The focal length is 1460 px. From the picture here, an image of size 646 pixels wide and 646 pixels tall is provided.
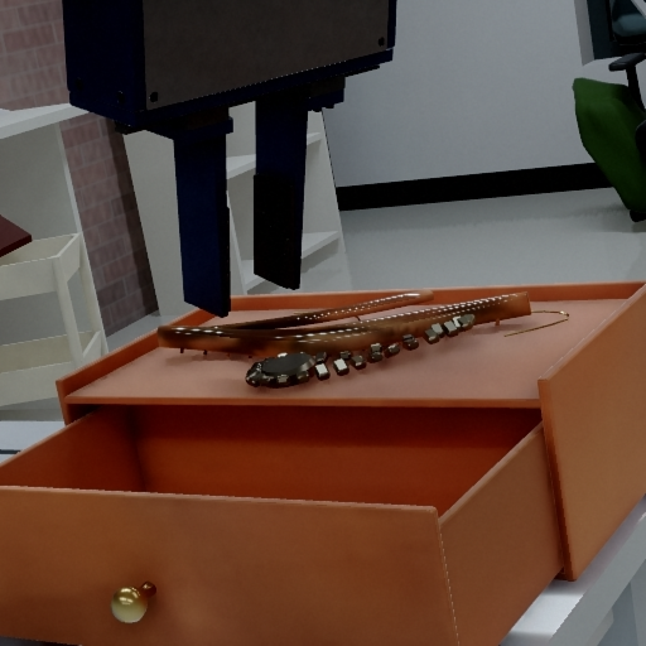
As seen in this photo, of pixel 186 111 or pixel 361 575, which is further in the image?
pixel 186 111

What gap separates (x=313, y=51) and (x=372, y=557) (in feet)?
0.792

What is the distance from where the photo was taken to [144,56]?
566mm

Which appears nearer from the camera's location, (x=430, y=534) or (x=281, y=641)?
(x=430, y=534)

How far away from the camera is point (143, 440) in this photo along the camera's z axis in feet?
2.329

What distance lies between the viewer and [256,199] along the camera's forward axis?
0.683 metres

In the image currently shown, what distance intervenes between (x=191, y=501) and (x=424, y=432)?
5.31 inches

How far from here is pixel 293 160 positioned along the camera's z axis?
0.661 meters

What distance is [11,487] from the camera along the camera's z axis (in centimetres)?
57.8

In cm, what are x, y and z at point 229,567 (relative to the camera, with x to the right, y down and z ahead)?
(-3.4, 8.9, 53.0)

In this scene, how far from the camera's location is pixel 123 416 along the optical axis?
705 millimetres

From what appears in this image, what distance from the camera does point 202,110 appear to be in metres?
0.603

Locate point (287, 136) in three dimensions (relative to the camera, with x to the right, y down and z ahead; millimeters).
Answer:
(-16, -84, 659)

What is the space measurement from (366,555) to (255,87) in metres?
0.218

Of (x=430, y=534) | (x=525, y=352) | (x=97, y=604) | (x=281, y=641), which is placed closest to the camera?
(x=430, y=534)

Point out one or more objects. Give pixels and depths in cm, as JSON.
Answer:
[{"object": "glossy brown ornament", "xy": [278, 340], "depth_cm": 66.4}, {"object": "grey metal bracelet", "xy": [266, 371], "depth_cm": 63.3}]

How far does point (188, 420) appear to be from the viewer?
0.692 meters

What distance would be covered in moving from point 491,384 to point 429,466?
0.064m
